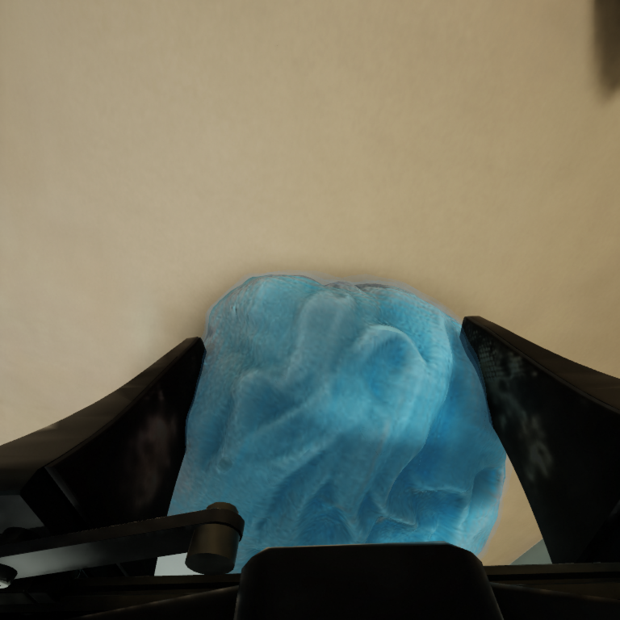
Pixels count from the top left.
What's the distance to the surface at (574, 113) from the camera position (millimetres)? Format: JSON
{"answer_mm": 123}
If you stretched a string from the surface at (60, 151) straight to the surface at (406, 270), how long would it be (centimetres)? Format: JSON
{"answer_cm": 16.6}
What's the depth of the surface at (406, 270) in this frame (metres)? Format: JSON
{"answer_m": 0.158}
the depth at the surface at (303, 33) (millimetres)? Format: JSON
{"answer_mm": 112}
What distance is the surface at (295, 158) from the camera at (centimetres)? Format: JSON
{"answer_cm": 13.2}
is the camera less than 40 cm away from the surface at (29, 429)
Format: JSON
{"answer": true}
